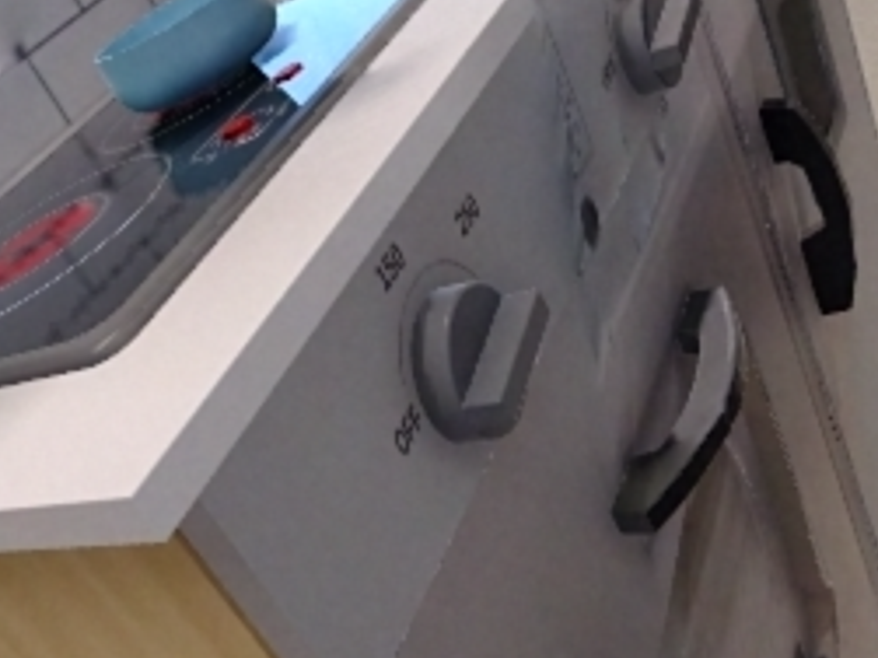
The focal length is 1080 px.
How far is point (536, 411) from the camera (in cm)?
30.8
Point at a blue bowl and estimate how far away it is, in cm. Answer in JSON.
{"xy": [187, 64], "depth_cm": 37.9}
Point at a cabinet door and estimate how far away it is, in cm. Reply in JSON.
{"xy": [869, 292], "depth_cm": 64.7}
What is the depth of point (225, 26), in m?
0.378
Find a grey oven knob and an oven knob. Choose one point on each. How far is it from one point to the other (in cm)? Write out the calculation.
Grey oven knob: at (655, 33), depth ≈ 37.5 cm
Oven knob: at (487, 330), depth ≈ 26.9 cm
Gap in the image plane ≈ 13.8 cm
Depth gap = 37.5 - 26.9 = 10.6 cm
Straight-line distance = √(gap in the image plane² + depth gap²) = √(13.8² + 10.6²) = 17.4 cm
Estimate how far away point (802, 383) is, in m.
0.521
